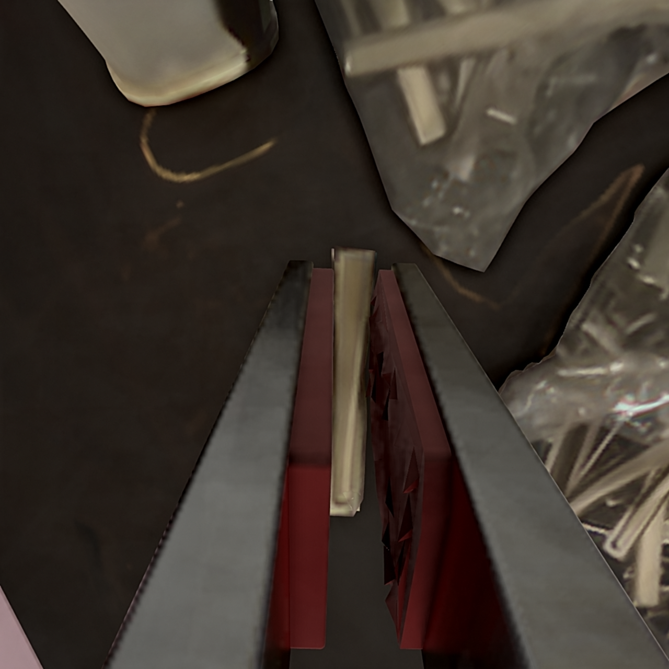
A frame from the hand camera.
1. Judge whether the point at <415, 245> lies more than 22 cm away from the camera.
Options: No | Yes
No
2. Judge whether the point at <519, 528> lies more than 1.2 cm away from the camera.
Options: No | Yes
Yes
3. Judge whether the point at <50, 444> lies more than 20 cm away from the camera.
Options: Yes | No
No
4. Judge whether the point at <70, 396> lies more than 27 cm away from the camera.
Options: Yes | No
No
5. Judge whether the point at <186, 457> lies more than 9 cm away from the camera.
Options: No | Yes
Yes
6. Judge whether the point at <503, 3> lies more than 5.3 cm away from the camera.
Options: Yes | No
Yes
